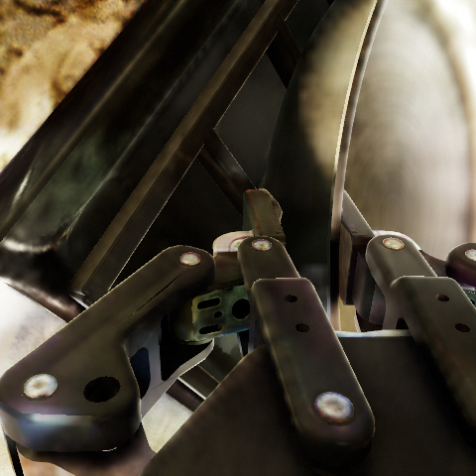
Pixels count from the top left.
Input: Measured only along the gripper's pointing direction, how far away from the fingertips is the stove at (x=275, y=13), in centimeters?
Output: 7.0
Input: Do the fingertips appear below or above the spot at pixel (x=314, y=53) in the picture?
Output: below
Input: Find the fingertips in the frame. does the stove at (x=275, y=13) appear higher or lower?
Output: higher
